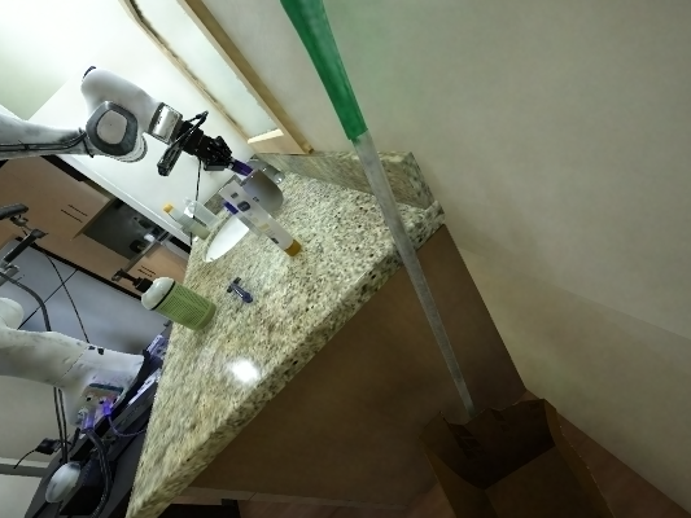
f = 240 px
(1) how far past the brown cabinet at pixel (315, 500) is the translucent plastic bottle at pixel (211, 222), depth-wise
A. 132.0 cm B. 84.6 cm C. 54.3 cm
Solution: C
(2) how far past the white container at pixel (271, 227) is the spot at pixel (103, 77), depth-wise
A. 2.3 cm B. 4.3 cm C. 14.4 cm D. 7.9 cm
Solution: D
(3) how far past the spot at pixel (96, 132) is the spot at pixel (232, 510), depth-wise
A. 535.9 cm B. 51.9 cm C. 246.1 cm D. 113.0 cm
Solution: B
